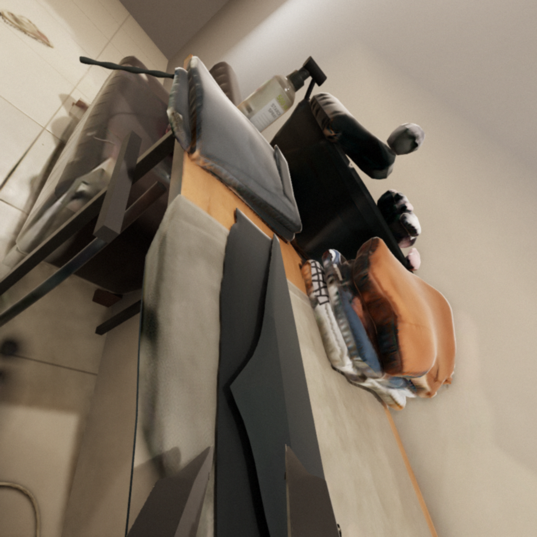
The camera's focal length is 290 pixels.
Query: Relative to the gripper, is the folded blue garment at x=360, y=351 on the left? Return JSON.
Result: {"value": false}
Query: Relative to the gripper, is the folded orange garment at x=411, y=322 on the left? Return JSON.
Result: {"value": false}
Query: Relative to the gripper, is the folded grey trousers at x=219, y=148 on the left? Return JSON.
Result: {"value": true}
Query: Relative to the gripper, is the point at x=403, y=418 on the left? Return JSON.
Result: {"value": false}
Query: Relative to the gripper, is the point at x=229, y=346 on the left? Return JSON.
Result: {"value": true}
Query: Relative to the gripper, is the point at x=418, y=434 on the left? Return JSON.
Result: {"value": false}
